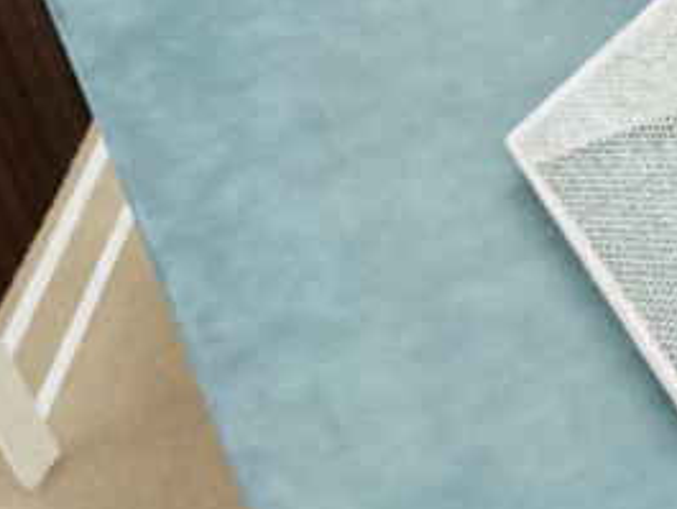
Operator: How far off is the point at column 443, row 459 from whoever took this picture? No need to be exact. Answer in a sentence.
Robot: In this image, the depth of the point at column 443, row 459 is roughly 73 centimeters.
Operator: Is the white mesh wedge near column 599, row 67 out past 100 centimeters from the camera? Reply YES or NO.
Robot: NO
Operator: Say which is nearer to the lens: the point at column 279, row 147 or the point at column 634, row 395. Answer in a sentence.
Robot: For the point at column 279, row 147 versus the point at column 634, row 395, closer to the camera is the point at column 634, row 395.
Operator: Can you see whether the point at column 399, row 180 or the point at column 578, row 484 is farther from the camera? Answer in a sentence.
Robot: As for the point at column 399, row 180 and the point at column 578, row 484, the farther away is the point at column 399, row 180.
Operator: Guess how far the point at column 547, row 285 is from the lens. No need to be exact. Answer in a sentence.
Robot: The camera is separated from the point at column 547, row 285 by 78 centimeters.
